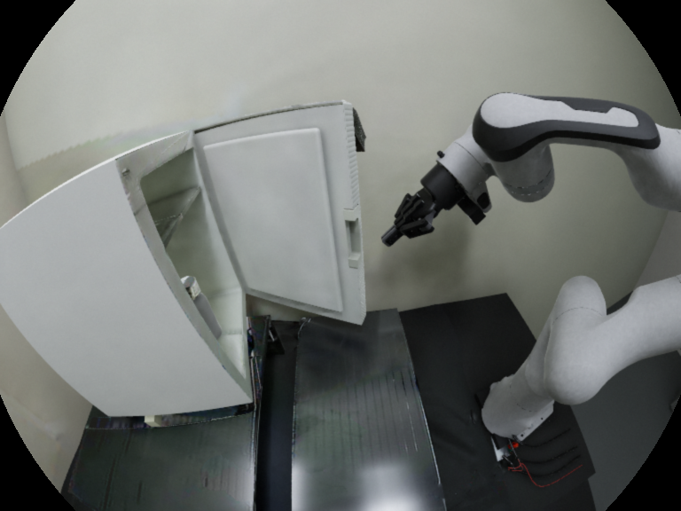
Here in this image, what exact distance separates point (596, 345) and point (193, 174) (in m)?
0.742

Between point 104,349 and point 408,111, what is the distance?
0.716 meters

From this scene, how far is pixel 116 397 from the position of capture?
11.62 inches

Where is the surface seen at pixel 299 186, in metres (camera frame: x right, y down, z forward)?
(-0.065, -0.109, 0.388)

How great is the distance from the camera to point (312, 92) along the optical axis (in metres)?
0.442

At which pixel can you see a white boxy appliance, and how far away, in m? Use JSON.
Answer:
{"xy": [252, 213], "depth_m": 0.463}

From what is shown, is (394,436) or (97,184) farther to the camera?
(394,436)

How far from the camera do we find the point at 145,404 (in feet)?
1.070

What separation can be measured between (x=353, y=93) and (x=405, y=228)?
304mm

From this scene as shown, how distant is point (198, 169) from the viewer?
0.444 metres

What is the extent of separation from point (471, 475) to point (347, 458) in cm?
31.7

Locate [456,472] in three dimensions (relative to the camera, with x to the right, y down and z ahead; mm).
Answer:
(262, 490, 381)

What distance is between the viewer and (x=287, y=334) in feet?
2.577

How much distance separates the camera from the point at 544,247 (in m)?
0.763

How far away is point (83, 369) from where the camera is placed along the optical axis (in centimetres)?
23.9

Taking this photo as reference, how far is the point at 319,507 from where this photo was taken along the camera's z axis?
27.0 centimetres

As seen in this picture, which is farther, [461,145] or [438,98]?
[438,98]

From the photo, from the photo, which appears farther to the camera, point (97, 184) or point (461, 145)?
point (461, 145)
